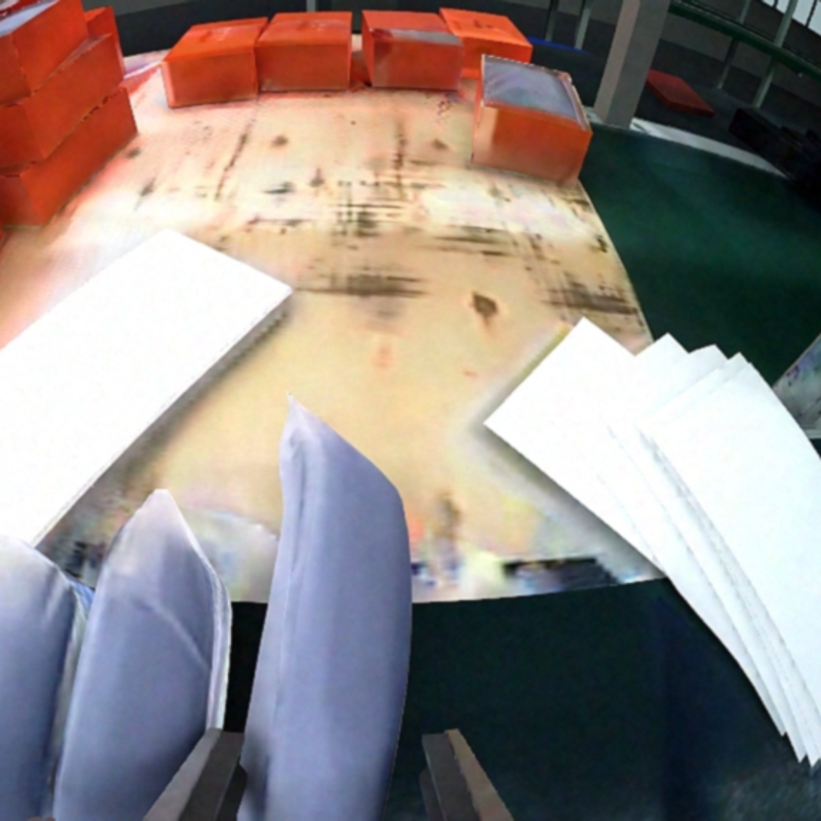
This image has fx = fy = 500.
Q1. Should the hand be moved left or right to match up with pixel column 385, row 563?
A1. right

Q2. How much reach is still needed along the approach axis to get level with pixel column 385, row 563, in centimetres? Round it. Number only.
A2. 1

